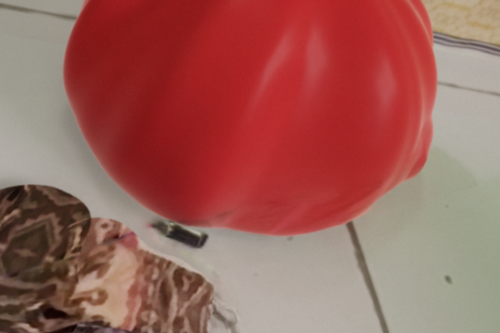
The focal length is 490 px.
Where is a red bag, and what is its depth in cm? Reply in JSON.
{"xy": [232, 109], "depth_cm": 23.6}
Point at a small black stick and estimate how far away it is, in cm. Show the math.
Position in the image: (175, 229)
Opposite edges: (167, 229), (199, 240)
Span in the image = sqrt((199 - 167)^2 + (240 - 229)^2) = 34 px
Physical span ≈ 2.1 cm
Distance from the camera = focal length * physical span / span in the image = 490 * 2.1 / 34 = 30.3 cm
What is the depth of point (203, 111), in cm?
24.0
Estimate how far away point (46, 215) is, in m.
0.260
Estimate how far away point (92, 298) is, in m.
0.234
